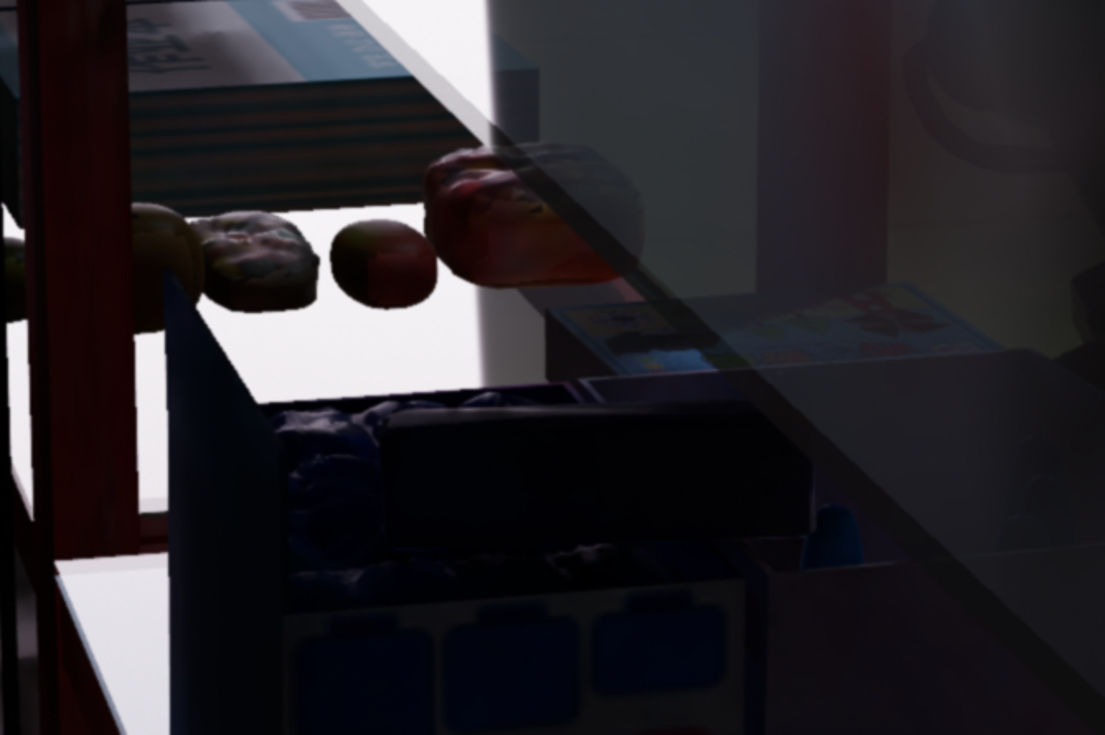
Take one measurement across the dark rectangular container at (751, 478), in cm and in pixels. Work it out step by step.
Actual size ~ 10.3 cm
Edge pixels: (381, 480), (812, 466)
Size in pixels = sqrt((812 - 381)**2 + (480 - 466)**2) = 431 px
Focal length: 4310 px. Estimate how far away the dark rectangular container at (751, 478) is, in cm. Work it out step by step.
Distance from the camera = focal length * actual size / size in pixels = 4310 * 10.3 / 431 = 103.0 cm
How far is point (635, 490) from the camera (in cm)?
102.7
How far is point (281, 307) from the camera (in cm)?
176.3
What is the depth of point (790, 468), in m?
1.023
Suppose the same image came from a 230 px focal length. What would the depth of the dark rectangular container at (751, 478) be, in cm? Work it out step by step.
Distance from the camera = focal length * actual size / size in pixels = 230 * 10.3 / 431 = 5.5 cm
